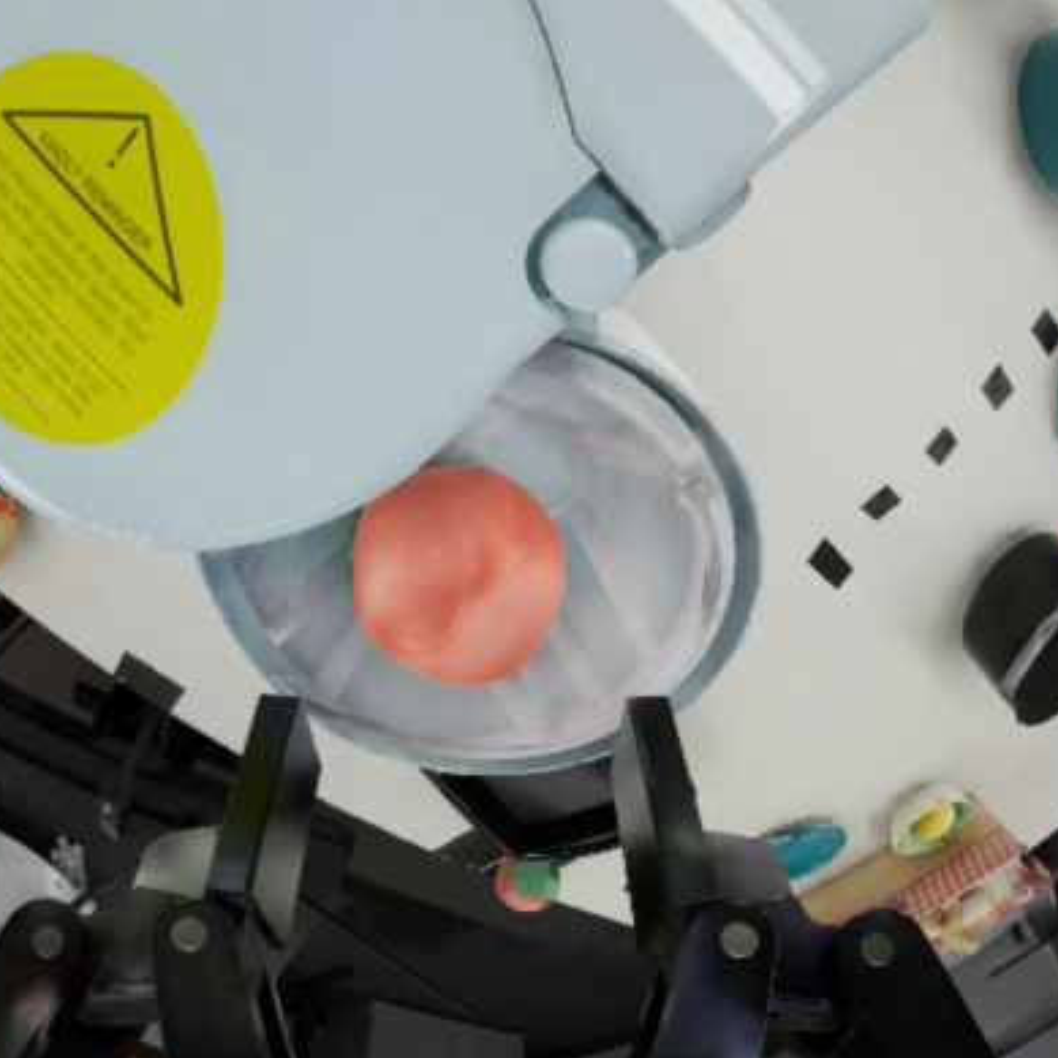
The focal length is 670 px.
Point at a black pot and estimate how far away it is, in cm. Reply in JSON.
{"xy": [1015, 618], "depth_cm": 30.7}
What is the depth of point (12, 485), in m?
0.10
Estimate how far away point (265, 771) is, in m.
0.09
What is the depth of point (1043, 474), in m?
0.33
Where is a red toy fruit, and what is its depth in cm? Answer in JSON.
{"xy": [447, 588], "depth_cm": 13.6}
